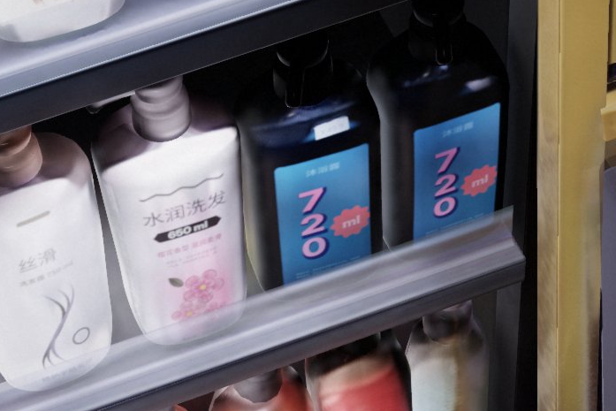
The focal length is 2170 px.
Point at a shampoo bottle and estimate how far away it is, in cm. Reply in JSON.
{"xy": [155, 187], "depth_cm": 121.9}
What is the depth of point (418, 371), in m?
1.494
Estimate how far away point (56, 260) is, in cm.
124.0
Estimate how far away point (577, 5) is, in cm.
100.2
